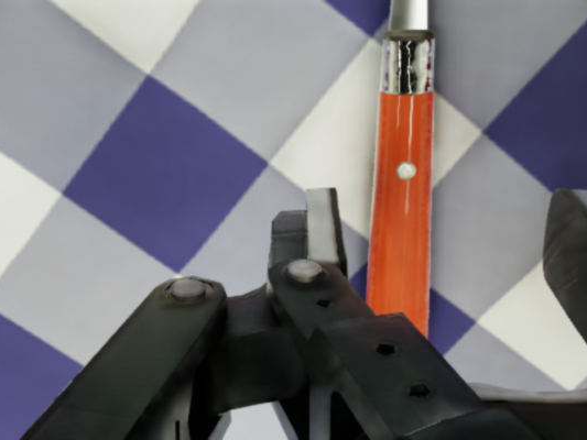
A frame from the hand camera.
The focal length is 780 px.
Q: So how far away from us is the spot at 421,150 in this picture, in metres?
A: 0.198 metres
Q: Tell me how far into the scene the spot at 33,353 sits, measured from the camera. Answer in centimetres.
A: 23.2 centimetres
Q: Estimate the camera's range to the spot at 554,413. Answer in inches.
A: 3.7 inches
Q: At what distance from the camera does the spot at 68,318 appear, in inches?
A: 9.0 inches
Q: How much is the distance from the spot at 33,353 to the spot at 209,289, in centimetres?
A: 13.4 centimetres
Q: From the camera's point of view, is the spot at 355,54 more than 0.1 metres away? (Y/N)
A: Y
